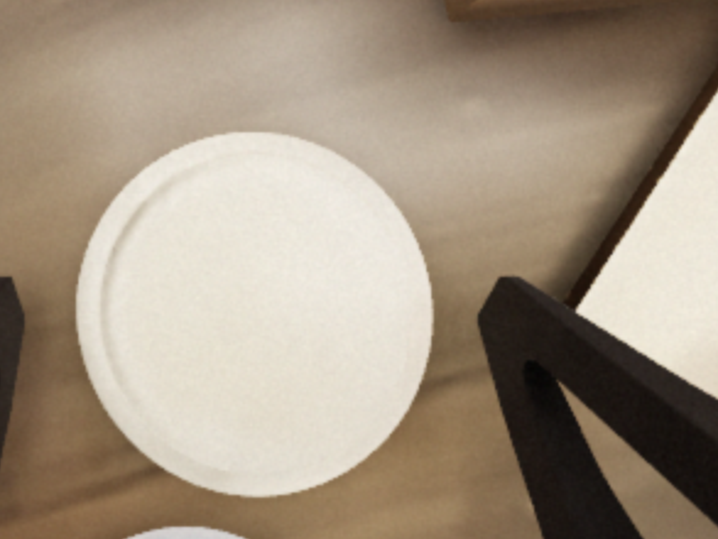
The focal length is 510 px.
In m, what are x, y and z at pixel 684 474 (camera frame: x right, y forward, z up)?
(0.034, 0.084, -0.023)

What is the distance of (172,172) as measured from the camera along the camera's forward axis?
0.11 m

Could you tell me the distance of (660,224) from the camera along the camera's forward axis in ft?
0.47

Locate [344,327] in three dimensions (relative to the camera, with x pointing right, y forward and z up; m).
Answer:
(-0.007, 0.121, -0.011)

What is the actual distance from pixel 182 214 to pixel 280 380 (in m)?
0.04

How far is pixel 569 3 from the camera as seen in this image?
0.14m

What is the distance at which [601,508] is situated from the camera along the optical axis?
10.6 centimetres

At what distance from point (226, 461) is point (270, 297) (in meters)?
0.04

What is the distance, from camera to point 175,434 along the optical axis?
4.38 inches

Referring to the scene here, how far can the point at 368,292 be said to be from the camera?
0.401 ft

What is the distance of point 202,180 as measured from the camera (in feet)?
0.36

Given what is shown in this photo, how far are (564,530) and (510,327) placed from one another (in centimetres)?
3.2

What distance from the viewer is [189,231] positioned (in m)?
0.11

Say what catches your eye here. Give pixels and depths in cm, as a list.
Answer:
- cream round lid (283, 246): 11.5 cm
